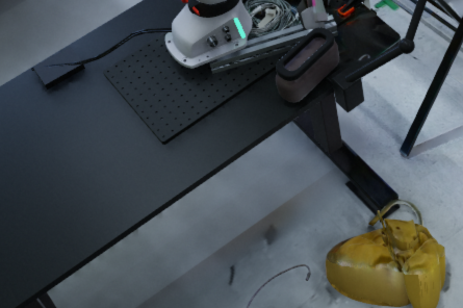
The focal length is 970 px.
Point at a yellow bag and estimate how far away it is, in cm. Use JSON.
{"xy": [395, 256], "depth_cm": 268.5}
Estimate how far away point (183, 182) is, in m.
2.243
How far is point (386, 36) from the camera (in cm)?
244.6
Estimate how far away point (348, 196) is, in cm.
298.0
